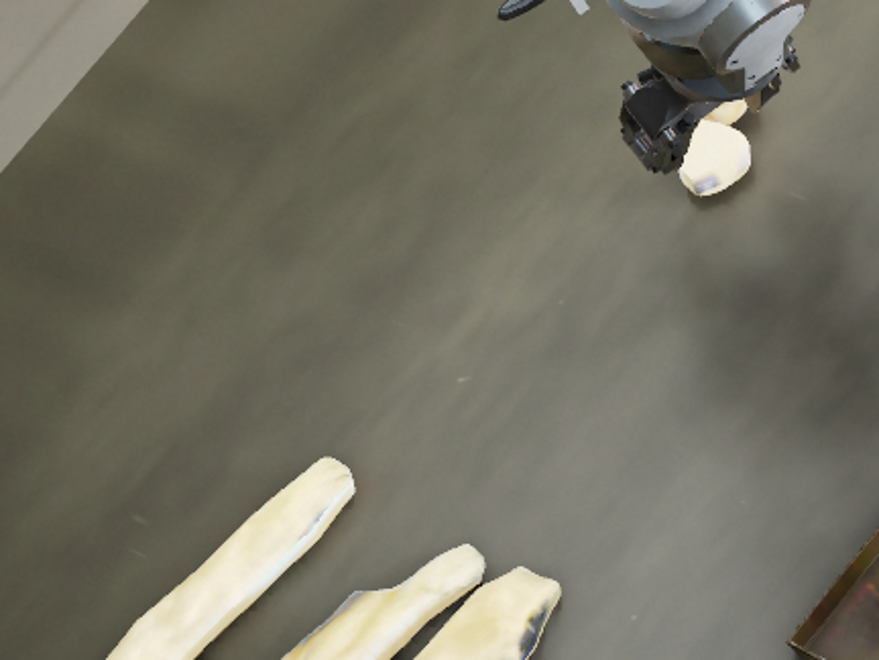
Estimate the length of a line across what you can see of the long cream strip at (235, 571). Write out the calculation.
True size ≈ 3.5 cm
Edges: (215, 551), (258, 596)
Size in the image = √((258 - 215)² + (596 - 551)²) = 62 px
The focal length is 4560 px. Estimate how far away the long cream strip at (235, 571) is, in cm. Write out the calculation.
Depth = focal length × true size / size in the image = 4560 × 3.5 / 62 = 257.4 cm
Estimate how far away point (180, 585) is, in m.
2.497
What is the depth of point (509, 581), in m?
2.416
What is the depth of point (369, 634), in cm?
242.5
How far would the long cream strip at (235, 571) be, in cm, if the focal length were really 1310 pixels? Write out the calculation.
Depth = focal length × true size / size in the image = 1310 × 3.5 / 62 = 74.0 cm
